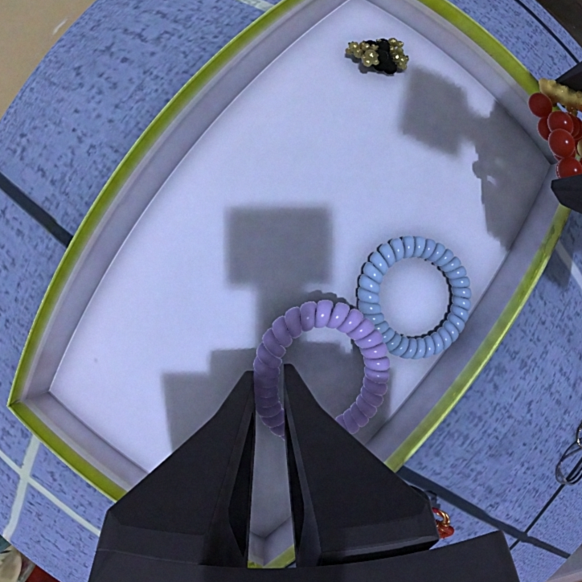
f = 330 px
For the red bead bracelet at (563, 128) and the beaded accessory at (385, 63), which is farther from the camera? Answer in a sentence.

Between the red bead bracelet at (563, 128) and the beaded accessory at (385, 63), the object deeper in the scene is the beaded accessory.

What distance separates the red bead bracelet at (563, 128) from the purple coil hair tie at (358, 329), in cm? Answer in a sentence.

The distance from the red bead bracelet at (563, 128) to the purple coil hair tie at (358, 329) is 10.7 cm.

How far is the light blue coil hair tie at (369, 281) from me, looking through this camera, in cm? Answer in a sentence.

The z-distance from the camera to the light blue coil hair tie at (369, 281) is 13.0 cm.

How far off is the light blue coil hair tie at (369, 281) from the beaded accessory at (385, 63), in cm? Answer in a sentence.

Between the beaded accessory at (385, 63) and the light blue coil hair tie at (369, 281), the distance is 10.6 cm.

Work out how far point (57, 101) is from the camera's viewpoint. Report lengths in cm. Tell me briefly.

Looking through the camera, point (57, 101) is about 12.4 cm away.

